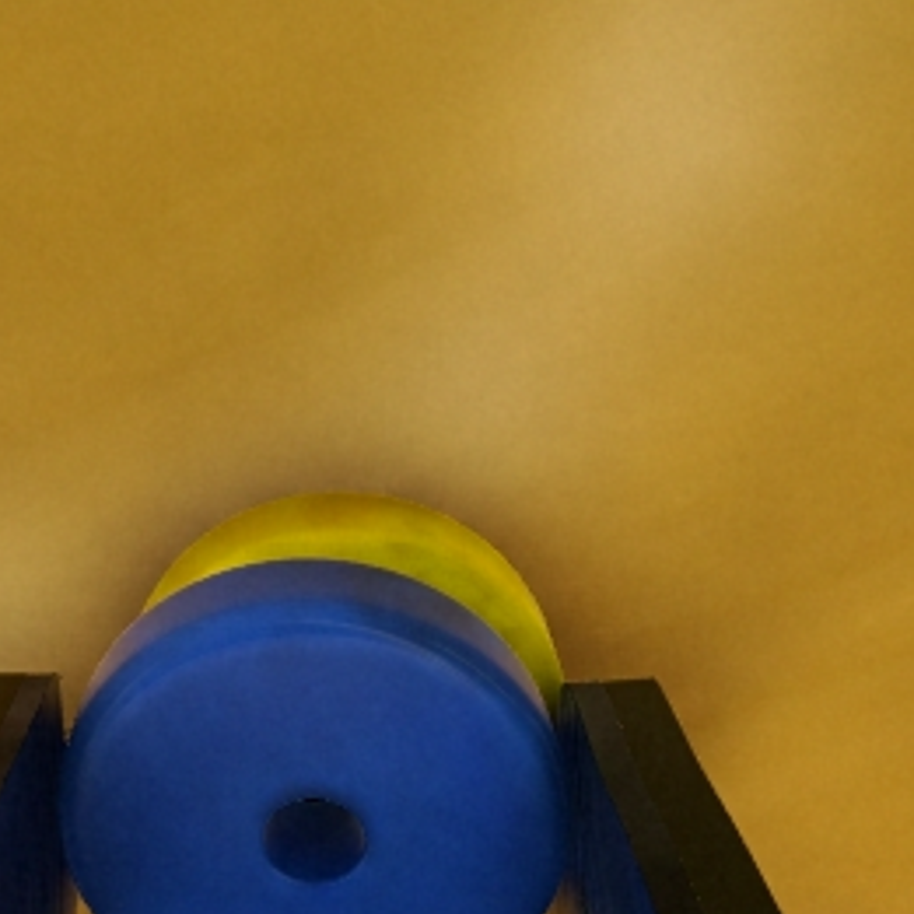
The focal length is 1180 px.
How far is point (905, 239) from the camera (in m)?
0.088
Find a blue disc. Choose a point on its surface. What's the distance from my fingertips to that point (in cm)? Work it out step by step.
Where the fingertips would meet: pixel (314, 774), depth ≈ 9.4 cm
Blue disc: pixel (271, 698), depth ≈ 8.2 cm
Forward = object depth − fingertip depth = 8.2 − 9.4 = -1.2 cm
Right of the fingertips ≈ -0.3 cm
Down from the fingertips ≈ -0.8 cm
Total distance = √(forward² + right² + down²) = √((-1.2)² + (-0.3)² + (-0.8)²) = 1.5 cm
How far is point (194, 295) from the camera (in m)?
0.090
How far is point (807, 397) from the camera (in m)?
0.094
